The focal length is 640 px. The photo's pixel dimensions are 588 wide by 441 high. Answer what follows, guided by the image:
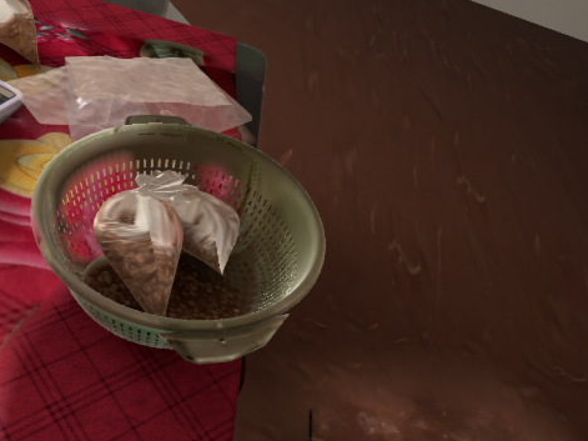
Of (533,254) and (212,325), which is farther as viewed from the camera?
(533,254)

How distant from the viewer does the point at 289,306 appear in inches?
20.31

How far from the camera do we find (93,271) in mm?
591

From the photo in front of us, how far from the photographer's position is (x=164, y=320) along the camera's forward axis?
1.534 ft

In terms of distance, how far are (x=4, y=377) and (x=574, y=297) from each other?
6.143 ft

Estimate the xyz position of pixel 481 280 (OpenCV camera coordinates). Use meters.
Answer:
(0.551, 0.176, 1.930)

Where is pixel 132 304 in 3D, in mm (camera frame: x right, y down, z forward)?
(-146, 76, 574)

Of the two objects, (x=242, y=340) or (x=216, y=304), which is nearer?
(x=242, y=340)

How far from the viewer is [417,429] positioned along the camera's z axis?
4.902 ft

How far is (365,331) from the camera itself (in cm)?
163.8

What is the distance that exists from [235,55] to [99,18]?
0.683 ft

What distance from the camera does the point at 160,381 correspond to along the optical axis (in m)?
0.56

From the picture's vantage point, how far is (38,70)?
0.80 m

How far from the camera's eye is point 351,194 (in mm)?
1999

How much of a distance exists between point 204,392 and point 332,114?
1804mm

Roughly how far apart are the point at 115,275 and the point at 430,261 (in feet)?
4.69

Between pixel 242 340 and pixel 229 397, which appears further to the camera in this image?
pixel 229 397
